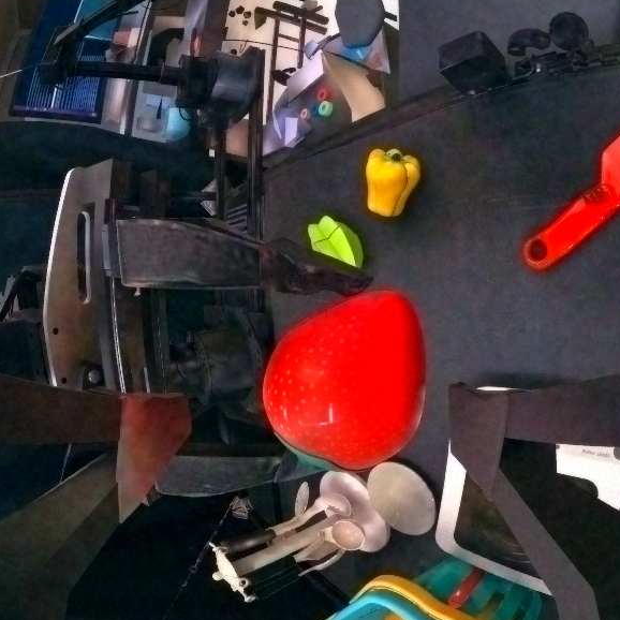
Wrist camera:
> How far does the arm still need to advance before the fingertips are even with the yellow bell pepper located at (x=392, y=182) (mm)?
190 millimeters
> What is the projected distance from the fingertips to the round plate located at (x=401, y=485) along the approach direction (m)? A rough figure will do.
0.23 meters
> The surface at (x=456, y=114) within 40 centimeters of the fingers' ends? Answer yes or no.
yes
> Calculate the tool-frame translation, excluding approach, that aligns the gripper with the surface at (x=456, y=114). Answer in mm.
right by 122 millimeters / up by 179 millimeters
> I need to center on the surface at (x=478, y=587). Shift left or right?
right
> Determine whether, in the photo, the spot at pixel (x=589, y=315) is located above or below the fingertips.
above
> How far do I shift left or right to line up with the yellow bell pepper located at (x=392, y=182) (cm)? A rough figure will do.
right by 6 centimeters
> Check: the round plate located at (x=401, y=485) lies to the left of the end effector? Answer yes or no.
no
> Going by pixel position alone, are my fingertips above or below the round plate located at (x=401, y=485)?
above
